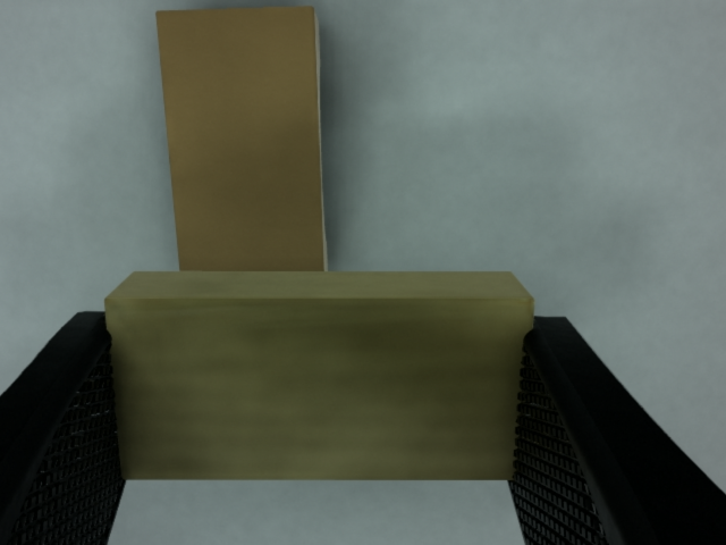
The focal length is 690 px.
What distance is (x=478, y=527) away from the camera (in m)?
0.18

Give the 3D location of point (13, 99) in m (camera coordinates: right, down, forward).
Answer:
(-0.078, -0.039, 0.151)

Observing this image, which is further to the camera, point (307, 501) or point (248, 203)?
point (307, 501)

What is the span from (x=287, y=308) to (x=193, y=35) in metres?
0.06

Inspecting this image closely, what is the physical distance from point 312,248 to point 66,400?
63 mm

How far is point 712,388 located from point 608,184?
0.06 meters

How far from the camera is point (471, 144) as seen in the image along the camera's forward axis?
15.7 cm

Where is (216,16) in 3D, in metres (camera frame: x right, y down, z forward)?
(-0.026, -0.046, 0.123)

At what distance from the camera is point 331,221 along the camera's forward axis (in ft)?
0.53

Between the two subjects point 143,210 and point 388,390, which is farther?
point 143,210

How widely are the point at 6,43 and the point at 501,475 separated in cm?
13.5

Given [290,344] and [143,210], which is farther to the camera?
[143,210]

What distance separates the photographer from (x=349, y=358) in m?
0.09

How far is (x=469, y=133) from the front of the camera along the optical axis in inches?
6.17

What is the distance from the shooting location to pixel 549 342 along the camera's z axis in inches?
3.58

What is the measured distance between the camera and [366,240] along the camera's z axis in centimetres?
16.2

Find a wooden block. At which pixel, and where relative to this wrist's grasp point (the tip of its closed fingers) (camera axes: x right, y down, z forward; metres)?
(339, 401), offset (0.003, 0.006, -0.008)

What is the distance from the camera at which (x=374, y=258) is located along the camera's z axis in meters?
0.16
